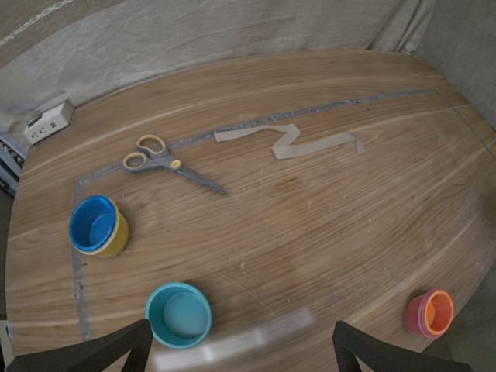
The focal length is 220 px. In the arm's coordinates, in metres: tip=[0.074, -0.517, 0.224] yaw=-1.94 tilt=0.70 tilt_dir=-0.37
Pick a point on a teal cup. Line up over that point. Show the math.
Teal cup: at (179, 329)
Where the gripper would land: (244, 320)
Error right in the picture ~ -0.077 m
Error up in the picture ~ -0.016 m
Picture right, in the arm's axes = (cos(yaw), sin(yaw)) = (cos(-1.94), sin(-1.94)) = (-0.361, -0.933)
Picture up, in the arm's axes = (-sin(yaw), cos(yaw)) = (0.933, -0.361)
Move = error right * picture right + error up * picture up = -0.077 * (-0.361, -0.933) + (-0.016) * (0.933, -0.361) = (0.013, 0.078) m
New position = tip + move = (0.074, -0.517) + (0.013, 0.078) = (0.087, -0.439) m
Length of the move = sqrt(0.013**2 + 0.078**2) = 0.079 m
Already lined up (within 0.02 m)? 0.079 >= 0.02, so no
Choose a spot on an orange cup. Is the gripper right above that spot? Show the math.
Orange cup: at (432, 315)
Where the gripper would land: (244, 320)
Error right in the picture ~ 0.263 m
Error up in the picture ~ -0.036 m, after correcting for the viewing angle (in raw pixels, the point is above the landing spot)
Picture right, in the arm's axes = (cos(yaw), sin(yaw)) = (cos(-1.94), sin(-1.94)) = (-0.361, -0.933)
Picture up, in the arm's axes = (-sin(yaw), cos(yaw)) = (0.933, -0.361)
Move = error right * picture right + error up * picture up = 0.263 * (-0.361, -0.933) + (-0.036) * (0.933, -0.361) = (-0.129, -0.232) m
New position = tip + move = (0.074, -0.517) + (-0.129, -0.232) = (-0.055, -0.749) m
Length of the move = sqrt((-0.129)**2 + (-0.232)**2) = 0.265 m
Lined up (within 0.02 m)? 0.265 >= 0.02, so no
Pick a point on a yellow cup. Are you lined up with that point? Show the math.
Yellow cup: at (118, 242)
Where the gripper would land: (244, 320)
Error right in the picture ~ -0.168 m
Error up in the picture ~ 0.084 m
Picture right, in the arm's axes = (cos(yaw), sin(yaw)) = (cos(-1.94), sin(-1.94)) = (-0.361, -0.933)
Picture up, in the arm's axes = (-sin(yaw), cos(yaw)) = (0.933, -0.361)
Move = error right * picture right + error up * picture up = -0.168 * (-0.361, -0.933) + 0.084 * (0.933, -0.361) = (0.139, 0.126) m
New position = tip + move = (0.074, -0.517) + (0.139, 0.126) = (0.213, -0.391) m
Length of the move = sqrt(0.139**2 + 0.126**2) = 0.188 m
Lined up (within 0.02 m)? 0.188 >= 0.02, so no
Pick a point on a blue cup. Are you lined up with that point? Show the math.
Blue cup: at (87, 229)
Where the gripper would land: (244, 320)
Error right in the picture ~ -0.234 m
Error up in the picture ~ 0.100 m
Picture right, in the arm's axes = (cos(yaw), sin(yaw)) = (cos(-1.94), sin(-1.94)) = (-0.361, -0.933)
Picture up, in the arm's axes = (-sin(yaw), cos(yaw)) = (0.933, -0.361)
Move = error right * picture right + error up * picture up = -0.234 * (-0.361, -0.933) + 0.100 * (0.933, -0.361) = (0.178, 0.182) m
New position = tip + move = (0.074, -0.517) + (0.178, 0.182) = (0.252, -0.335) m
Length of the move = sqrt(0.178**2 + 0.182**2) = 0.255 m
Lined up (within 0.02 m)? 0.255 >= 0.02, so no
